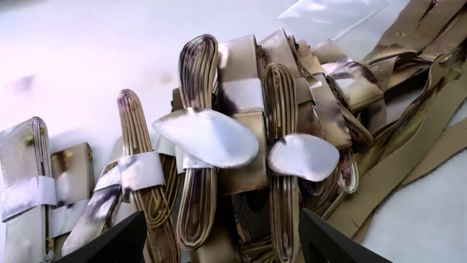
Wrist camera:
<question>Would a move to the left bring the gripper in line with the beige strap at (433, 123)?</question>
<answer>No.</answer>
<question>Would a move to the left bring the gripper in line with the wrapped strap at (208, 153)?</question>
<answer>Yes.</answer>
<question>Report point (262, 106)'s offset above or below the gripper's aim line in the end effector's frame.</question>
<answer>Up 1.7 cm.</answer>
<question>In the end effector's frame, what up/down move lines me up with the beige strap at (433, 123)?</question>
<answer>Down 5.0 cm.</answer>
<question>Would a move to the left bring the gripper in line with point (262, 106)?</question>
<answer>No.</answer>
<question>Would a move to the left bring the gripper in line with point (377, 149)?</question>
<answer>No.</answer>
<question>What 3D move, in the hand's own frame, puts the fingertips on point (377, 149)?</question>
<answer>Right 21.8 cm / down 6.7 cm / forward 20.1 cm.</answer>
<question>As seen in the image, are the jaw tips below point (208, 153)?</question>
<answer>Yes.</answer>
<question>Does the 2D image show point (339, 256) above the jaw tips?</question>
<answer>No.</answer>
